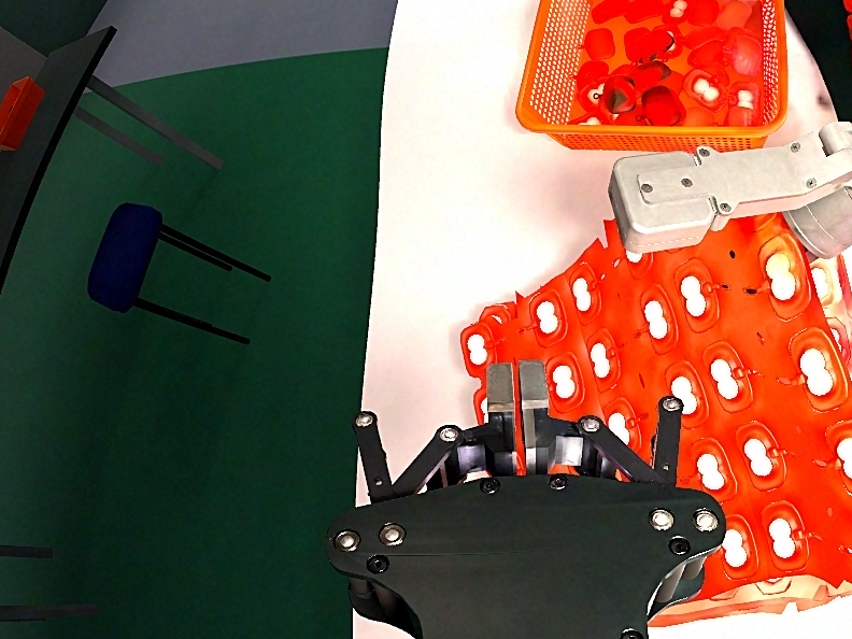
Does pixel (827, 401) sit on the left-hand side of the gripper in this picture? Nope.
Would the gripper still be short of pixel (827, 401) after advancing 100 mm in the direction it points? Nope.
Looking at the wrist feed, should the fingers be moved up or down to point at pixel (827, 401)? Down.
